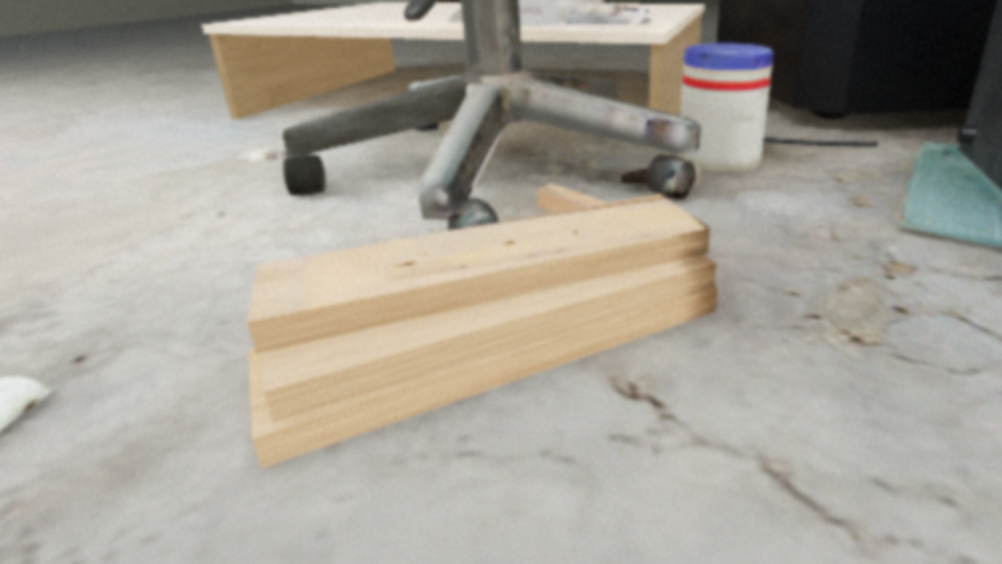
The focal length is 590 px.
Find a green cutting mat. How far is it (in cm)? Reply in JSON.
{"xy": [963, 198], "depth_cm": 73.7}
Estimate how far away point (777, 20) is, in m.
1.13
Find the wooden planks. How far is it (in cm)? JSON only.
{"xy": [558, 309], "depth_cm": 45.2}
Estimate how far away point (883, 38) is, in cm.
98.7
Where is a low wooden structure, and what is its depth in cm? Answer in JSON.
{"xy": [269, 44], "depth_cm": 127.8}
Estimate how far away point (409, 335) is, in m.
0.42
